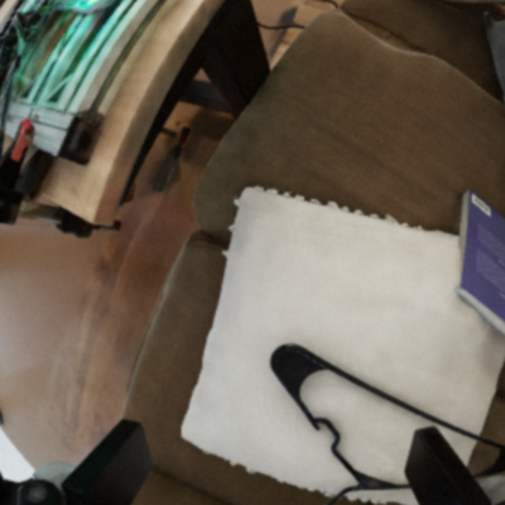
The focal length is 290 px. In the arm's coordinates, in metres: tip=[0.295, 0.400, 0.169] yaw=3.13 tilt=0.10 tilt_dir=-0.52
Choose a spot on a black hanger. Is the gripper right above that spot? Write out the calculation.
Black hanger: at (288, 358)
Spot straight below the gripper: (308, 306)
Gap right in the image ≈ -0.018 m
Gap up in the image ≈ -0.049 m
Image right, in the arm's axes = (cos(yaw), sin(yaw)) = (cos(3.13), sin(3.13)) = (-1.000, 0.012)
Image up, in the arm's axes = (-sin(yaw), cos(yaw)) = (-0.012, -1.000)
Move = gap right × image right + gap up × image up = -0.018 × (-1.000, 0.012) + (-0.049) × (-0.012, -1.000) = (0.019, 0.049) m
New position = tip + move = (0.295, 0.400) + (0.019, 0.049) = (0.314, 0.449) m
Length of the move = √(0.019² + 0.049²) = 0.053 m
Lined up (within 0.02 m)? 0.053 ≥ 0.02, so no
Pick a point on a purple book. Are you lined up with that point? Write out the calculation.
Purple book: at (489, 251)
Spot straight below the gripper: (308, 306)
Gap right in the image ≈ 0.248 m
Gap up in the image ≈ 0.061 m
Image right, in the arm's axes = (cos(yaw), sin(yaw)) = (cos(3.13), sin(3.13)) = (-1.000, 0.012)
Image up, in the arm's axes = (-sin(yaw), cos(yaw)) = (-0.012, -1.000)
Move = gap right × image right + gap up × image up = 0.248 × (-1.000, 0.012) + 0.061 × (-0.012, -1.000) = (-0.249, -0.058) m
New position = tip + move = (0.295, 0.400) + (-0.249, -0.058) = (0.046, 0.342) m
Length of the move = √((-0.249)² + (-0.058)²) = 0.256 m
Lined up (within 0.02 m)? 0.256 ≥ 0.02, so no
